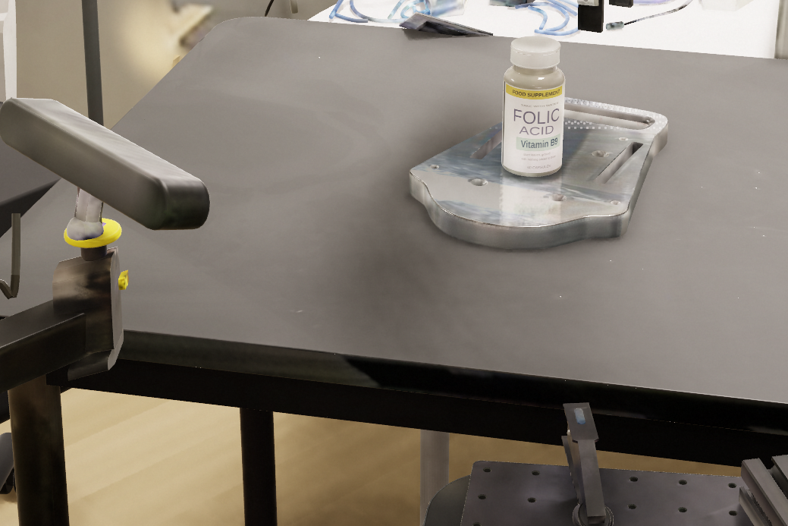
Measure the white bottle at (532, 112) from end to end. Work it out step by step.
Real span ≈ 9.0 cm
Endpoints: (531, 176), (534, 69)
Span in pixels = √((534 - 531)² + (176 - 69)²) = 107 px
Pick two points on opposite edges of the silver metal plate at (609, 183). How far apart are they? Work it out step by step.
Real span ≈ 21.1 cm
Endpoints: (411, 195), (653, 157)
Span in pixels = √((653 - 411)² + (195 - 157)²) = 245 px
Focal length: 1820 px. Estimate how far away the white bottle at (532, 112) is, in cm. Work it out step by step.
Depth = focal length × real span / span in pixels = 1820 × 9.0 / 107 = 153.1 cm
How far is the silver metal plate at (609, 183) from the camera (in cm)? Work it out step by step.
Depth = focal length × real span / span in pixels = 1820 × 21.1 / 245 = 156.7 cm
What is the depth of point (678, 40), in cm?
194.0
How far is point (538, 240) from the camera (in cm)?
141.9
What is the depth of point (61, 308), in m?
1.093
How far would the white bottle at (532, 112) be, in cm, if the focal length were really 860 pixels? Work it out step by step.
Depth = focal length × real span / span in pixels = 860 × 9.0 / 107 = 72.3 cm
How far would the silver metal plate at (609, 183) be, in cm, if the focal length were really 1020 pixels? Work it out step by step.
Depth = focal length × real span / span in pixels = 1020 × 21.1 / 245 = 87.8 cm
